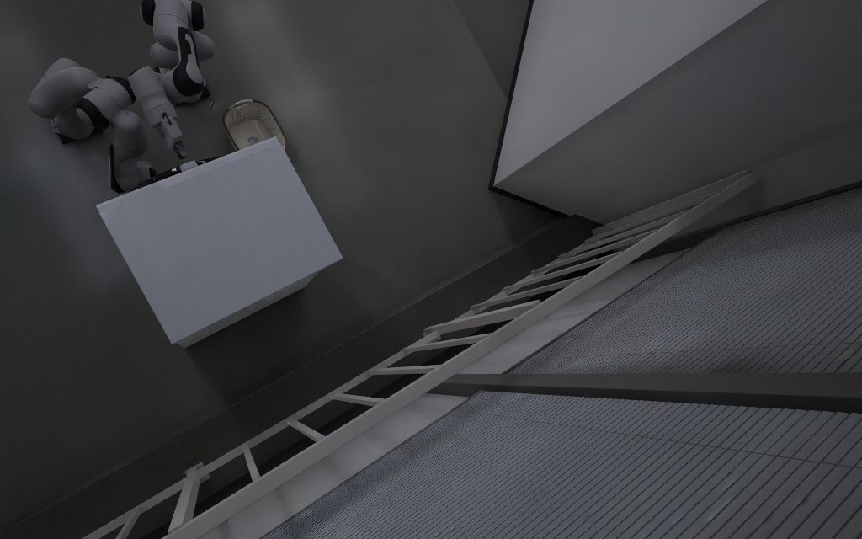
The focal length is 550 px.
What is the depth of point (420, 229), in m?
2.977
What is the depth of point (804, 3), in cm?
155.7
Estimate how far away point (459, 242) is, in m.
3.046
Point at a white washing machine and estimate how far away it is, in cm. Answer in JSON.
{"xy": [221, 269], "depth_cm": 176.9}
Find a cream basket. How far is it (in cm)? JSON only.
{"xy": [240, 137], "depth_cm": 271.5}
